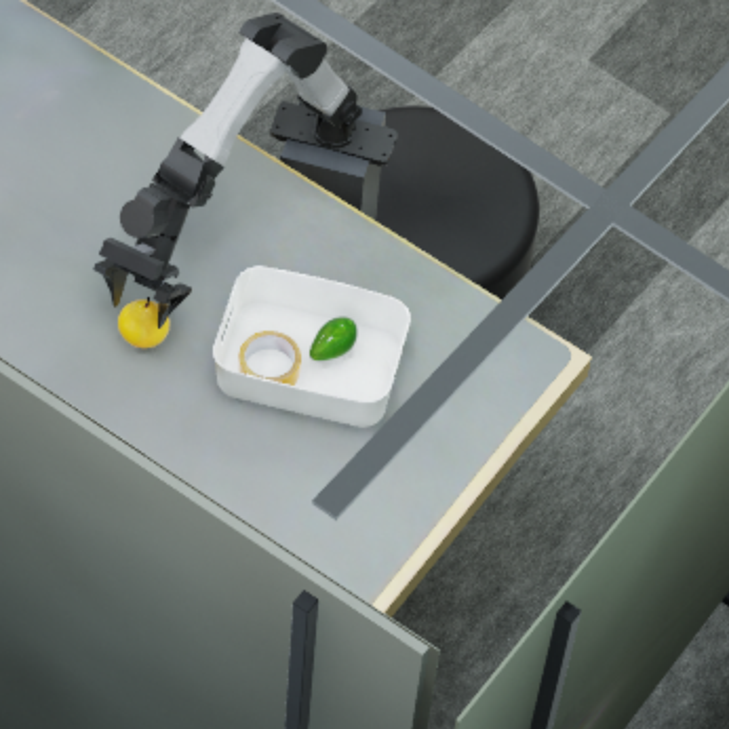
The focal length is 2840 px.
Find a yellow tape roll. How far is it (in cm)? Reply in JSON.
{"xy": [249, 348], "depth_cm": 437.7}
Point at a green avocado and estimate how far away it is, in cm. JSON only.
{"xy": [329, 348], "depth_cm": 437.7}
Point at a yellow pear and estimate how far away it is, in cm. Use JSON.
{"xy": [144, 325], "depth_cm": 433.1}
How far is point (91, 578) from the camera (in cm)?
407.0
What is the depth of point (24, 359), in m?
4.345
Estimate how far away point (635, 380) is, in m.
5.422
